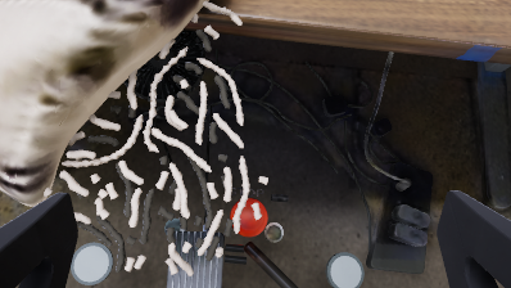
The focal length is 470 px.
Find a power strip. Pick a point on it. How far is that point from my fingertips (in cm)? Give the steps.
Where the fingertips would meet: pixel (256, 212), depth ≈ 11.5 cm
Power strip: pixel (387, 252), depth ≈ 107.3 cm
Ahead = object depth - fingertip depth = 107.3 - 11.5 = 95.8 cm
Right of the fingertips ≈ 29.5 cm
Down from the fingertips ≈ 34.1 cm
Distance = sqrt(ahead^2 + right^2 + down^2) = sqrt(95.8^2 + 29.5^2 + 34.1^2) = 105.9 cm
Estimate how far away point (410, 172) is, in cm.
114.7
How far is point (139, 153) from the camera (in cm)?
111.0
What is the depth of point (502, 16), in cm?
30.9
